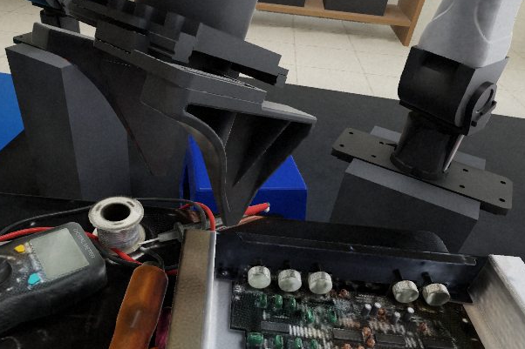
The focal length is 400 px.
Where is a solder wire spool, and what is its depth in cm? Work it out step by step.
Pixel: (107, 216)
Opposite edges: (115, 195), (119, 249)
Size in pixels = sqrt((119 - 115)^2 + (249 - 195)^2) = 54 px
Physical size: about 4.7 cm
Distance = focal length * physical size / size in pixels = 400 * 4.7 / 54 = 34.8 cm
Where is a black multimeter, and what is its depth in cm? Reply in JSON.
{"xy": [12, 299], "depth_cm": 26.7}
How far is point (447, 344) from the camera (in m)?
0.272
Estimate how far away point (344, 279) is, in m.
0.315
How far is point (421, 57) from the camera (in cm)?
40.1
